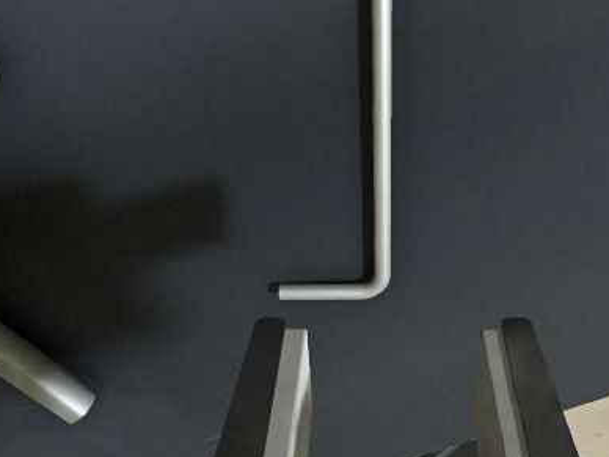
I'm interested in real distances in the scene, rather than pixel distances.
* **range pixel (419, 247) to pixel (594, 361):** 7cm
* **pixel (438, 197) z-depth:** 17cm
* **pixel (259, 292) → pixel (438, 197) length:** 6cm
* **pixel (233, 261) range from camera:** 19cm
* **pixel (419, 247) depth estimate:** 18cm
